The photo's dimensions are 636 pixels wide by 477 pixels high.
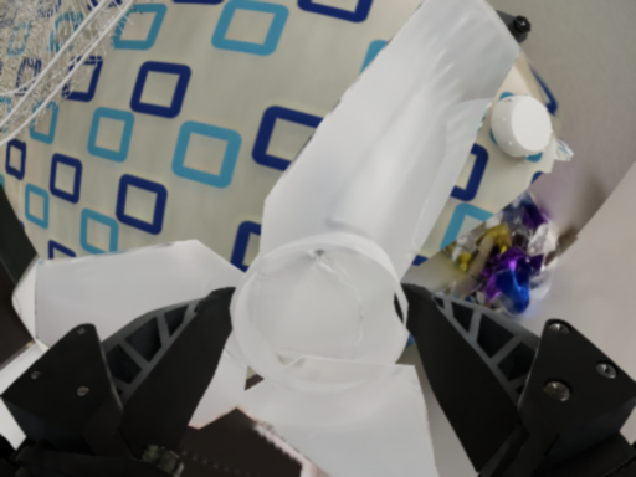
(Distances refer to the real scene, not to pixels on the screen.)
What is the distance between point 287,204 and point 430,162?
70 mm

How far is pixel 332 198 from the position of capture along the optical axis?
105mm

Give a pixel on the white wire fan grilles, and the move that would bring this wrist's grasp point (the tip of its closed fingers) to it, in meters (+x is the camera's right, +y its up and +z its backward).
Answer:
(96, 44), offset (-0.141, 0.150, -0.012)

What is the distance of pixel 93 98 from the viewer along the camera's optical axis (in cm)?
19.6

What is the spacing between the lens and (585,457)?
0.03 meters

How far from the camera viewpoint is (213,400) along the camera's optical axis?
135 millimetres

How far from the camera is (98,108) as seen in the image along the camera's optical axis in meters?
0.20

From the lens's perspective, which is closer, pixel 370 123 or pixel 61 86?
pixel 370 123

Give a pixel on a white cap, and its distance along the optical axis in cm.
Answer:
[517, 129], 16.4 cm

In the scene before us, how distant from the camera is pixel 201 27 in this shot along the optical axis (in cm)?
17.9

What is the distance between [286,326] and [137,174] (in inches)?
7.04

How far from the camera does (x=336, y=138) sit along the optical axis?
3.84 inches

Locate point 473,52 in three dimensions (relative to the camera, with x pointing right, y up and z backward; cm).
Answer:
(7.6, 9.0, -11.7)

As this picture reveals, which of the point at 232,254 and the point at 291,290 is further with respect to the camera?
the point at 232,254

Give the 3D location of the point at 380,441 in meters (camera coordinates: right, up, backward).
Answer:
(0.034, -0.111, -0.140)

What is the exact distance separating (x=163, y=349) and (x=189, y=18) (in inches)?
9.15

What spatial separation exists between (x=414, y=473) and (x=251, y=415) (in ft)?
0.38

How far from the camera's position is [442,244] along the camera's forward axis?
0.21 meters

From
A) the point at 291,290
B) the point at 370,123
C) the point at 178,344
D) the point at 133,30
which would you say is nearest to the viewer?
the point at 178,344
